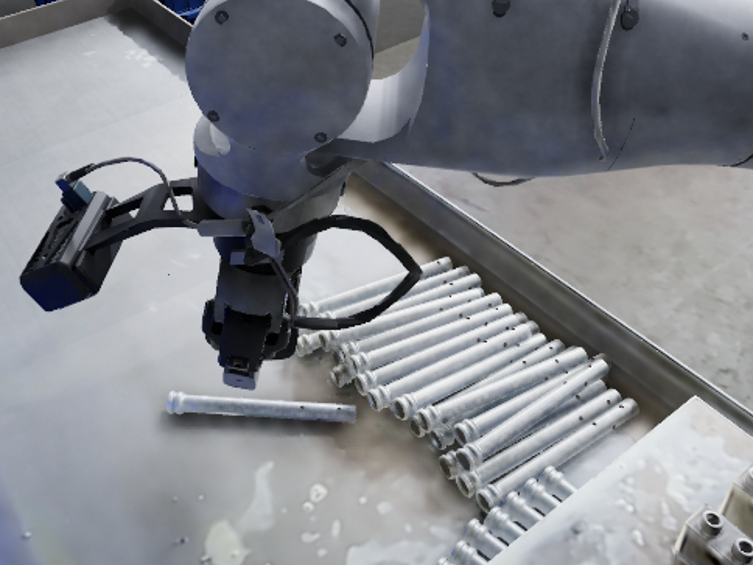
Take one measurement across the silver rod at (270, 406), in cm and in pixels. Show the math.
Real span: about 12.9 cm
Edge pixels: (166, 402), (356, 411)
Apparent span = sqrt((356 - 166)^2 + (411 - 402)^2) = 190 px
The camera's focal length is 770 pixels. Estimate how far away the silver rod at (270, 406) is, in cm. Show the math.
Depth = focal length * real span / apparent span = 770 * 12.9 / 190 = 52.3 cm
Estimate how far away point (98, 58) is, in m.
0.95
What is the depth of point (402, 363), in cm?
52.3
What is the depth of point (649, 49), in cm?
29.2
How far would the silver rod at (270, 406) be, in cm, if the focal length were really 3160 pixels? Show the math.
Depth = focal length * real span / apparent span = 3160 * 12.9 / 190 = 214.5 cm
